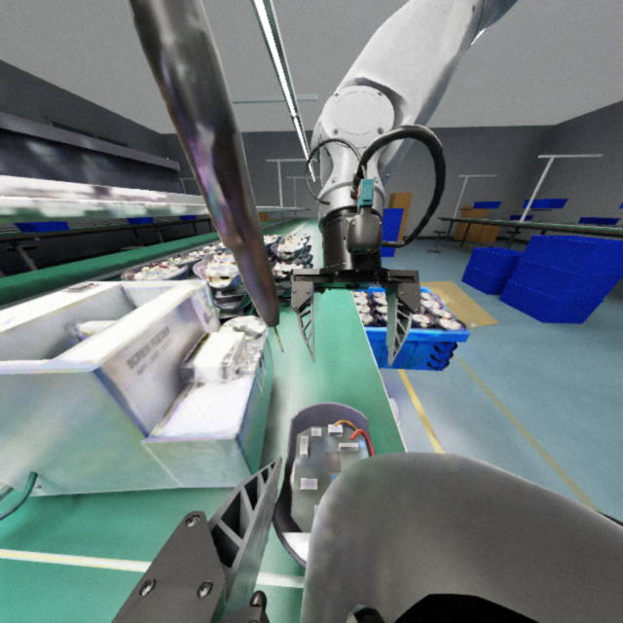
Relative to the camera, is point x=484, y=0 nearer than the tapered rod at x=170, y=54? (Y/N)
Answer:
N
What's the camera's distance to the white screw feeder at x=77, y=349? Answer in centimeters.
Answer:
10.4 centimeters
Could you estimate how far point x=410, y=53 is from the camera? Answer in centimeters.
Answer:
19.3 centimeters
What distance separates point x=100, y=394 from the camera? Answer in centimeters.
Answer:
10.0 centimeters
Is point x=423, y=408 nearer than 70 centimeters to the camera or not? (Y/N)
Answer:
N
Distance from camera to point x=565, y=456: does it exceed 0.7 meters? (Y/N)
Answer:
Y
